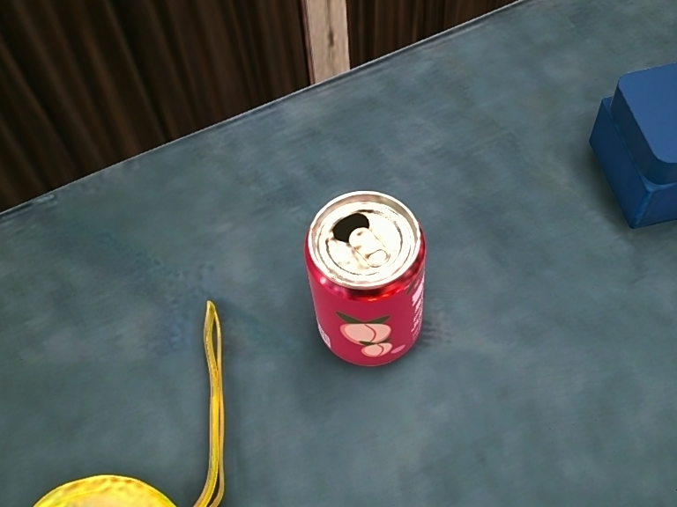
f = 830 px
Q1. Figure out the depth difference between the spot at pixel (71, 163) and the closer red drink can at (383, 260)
A1. 55.2 cm

Q2. distance camera the spot at pixel (309, 238)
A2. 35.3 cm

Q3. depth from camera for the spot at pixel (669, 180)
A3. 40.8 cm

